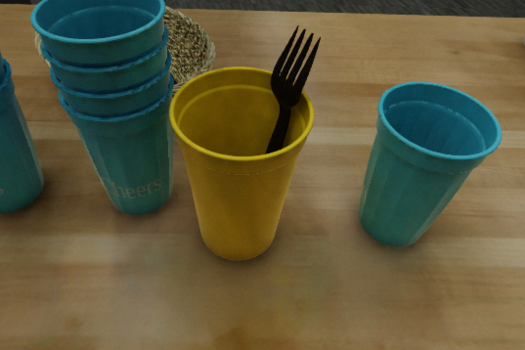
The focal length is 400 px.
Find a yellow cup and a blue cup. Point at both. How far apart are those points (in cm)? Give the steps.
Yellow cup: pixel (223, 161), depth: about 21.7 cm
Blue cup: pixel (400, 182), depth: about 26.8 cm
Offset across the image: about 11.6 cm
Depth offset = 26.8 - 21.7 = 5.1 cm
Distance = sqrt(offset across the image^2 + depth offset^2) = sqrt(11.6^2 + 5.1^2) = 12.7 cm
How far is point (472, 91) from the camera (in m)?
0.478
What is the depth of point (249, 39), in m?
0.548
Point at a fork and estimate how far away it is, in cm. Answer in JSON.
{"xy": [284, 87], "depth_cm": 25.2}
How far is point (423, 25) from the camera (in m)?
0.591
